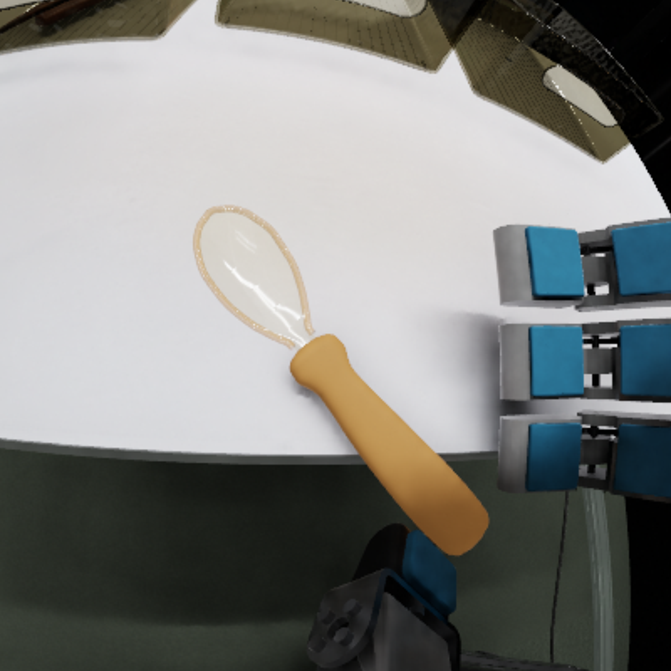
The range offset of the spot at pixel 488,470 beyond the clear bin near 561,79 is 548 mm.
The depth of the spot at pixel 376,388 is 123 mm.
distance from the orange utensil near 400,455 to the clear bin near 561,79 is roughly 440 mm
